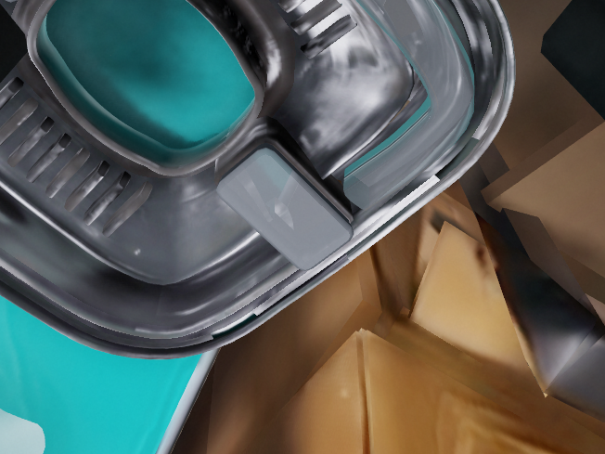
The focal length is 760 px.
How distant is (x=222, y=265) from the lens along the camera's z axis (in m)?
0.187

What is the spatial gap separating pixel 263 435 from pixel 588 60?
0.618 m

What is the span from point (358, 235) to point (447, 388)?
19.34 inches

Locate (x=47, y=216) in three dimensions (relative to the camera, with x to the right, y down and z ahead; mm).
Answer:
(-55, -2, 161)

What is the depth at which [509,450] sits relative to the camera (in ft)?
2.080

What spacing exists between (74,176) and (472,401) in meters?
0.540

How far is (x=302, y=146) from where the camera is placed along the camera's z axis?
16.3 centimetres

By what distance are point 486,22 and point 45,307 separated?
113mm

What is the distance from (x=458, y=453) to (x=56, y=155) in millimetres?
497

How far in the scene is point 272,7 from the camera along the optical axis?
0.489 ft

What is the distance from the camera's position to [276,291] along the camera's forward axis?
6.98 inches

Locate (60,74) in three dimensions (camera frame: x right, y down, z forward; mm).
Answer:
(-48, -31, 149)

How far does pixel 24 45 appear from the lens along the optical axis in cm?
11.5

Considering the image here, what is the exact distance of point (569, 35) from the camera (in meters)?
0.111

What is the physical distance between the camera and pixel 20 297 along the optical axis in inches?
6.57

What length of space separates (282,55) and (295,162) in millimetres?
22

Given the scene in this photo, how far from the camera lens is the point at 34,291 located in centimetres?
16.8

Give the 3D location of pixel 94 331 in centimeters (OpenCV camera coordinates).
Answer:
(-4.8, 2.4, 17.6)
